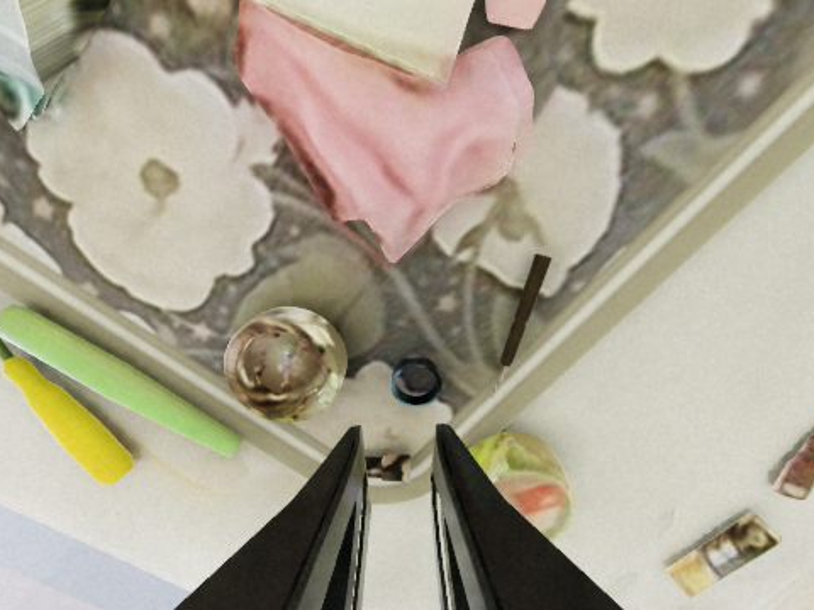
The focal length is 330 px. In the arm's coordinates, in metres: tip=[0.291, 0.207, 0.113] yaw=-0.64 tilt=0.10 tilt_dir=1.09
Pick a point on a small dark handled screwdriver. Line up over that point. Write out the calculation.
Small dark handled screwdriver: pixel (538, 266)
Spot straight below the gripper: (399, 359)
Offset right in the picture ≈ 0.055 m
Offset up in the picture ≈ 0.041 m
Picture right, in the arm's axes = (cos(yaw), sin(yaw)) = (cos(-0.64), sin(-0.64)) = (0.802, -0.597)
Picture up, in the arm's axes = (-sin(yaw), cos(yaw)) = (0.597, 0.802)
Move = offset right · picture right + offset up · picture up = 0.055 · (0.802, -0.597) + 0.041 · (0.597, 0.802) = (0.069, 0.000) m
Target = tip + move = (0.291, 0.207) + (0.069, 0.000) = (0.360, 0.207) m
Distance to move = √(0.069² + 0.000²) = 0.069 m
Lined up to begin with (within 0.02 m)? 0.069 ≥ 0.02, so no
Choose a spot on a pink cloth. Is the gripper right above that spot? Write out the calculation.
Pink cloth: pixel (331, 124)
Spot straight below the gripper: (399, 359)
Offset right in the picture ≈ -0.019 m
Offset up in the picture ≈ 0.091 m
Picture right, in the arm's axes = (cos(yaw), sin(yaw)) = (cos(-0.64), sin(-0.64)) = (0.802, -0.597)
Picture up, in the arm's axes = (-sin(yaw), cos(yaw)) = (0.597, 0.802)
Move = offset right · picture right + offset up · picture up = -0.019 · (0.802, -0.597) + 0.091 · (0.597, 0.802) = (0.039, 0.084) m
Target = tip + move = (0.291, 0.207) + (0.039, 0.084) = (0.330, 0.291) m
Distance to move = √(0.039² + 0.084²) = 0.093 m
Lined up (within 0.02 m)? 0.093 ≥ 0.02, so no
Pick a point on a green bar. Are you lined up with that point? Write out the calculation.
Green bar: pixel (60, 341)
Spot straight below the gripper: (399, 359)
Offset right in the picture ≈ -0.138 m
Offset up in the picture ≈ 0.016 m
Picture right, in the arm's axes = (cos(yaw), sin(yaw)) = (cos(-0.64), sin(-0.64)) = (0.802, -0.597)
Picture up, in the arm's axes = (-sin(yaw), cos(yaw)) = (0.597, 0.802)
Move = offset right · picture right + offset up · picture up = -0.138 · (0.802, -0.597) + 0.016 · (0.597, 0.802) = (-0.101, 0.095) m
Target = tip + move = (0.291, 0.207) + (-0.101, 0.095) = (0.190, 0.302) m
Distance to move = √((-0.101)² + 0.095²) = 0.139 m
Lined up (within 0.02 m)? 0.139 ≥ 0.02, so no
